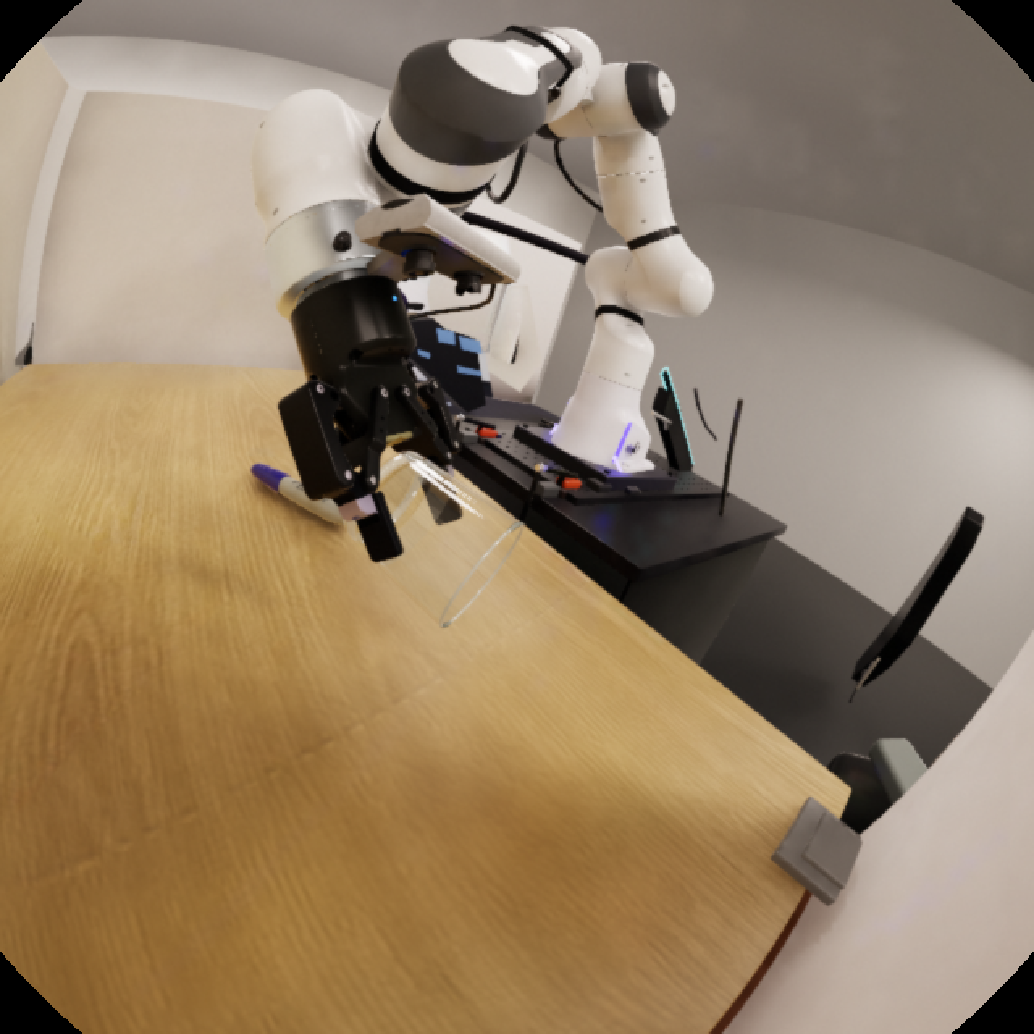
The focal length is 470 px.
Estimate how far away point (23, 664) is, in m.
0.15
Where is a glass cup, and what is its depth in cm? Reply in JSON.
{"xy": [461, 527], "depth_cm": 25.3}
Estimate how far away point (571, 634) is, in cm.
36.5
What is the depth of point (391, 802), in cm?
18.9
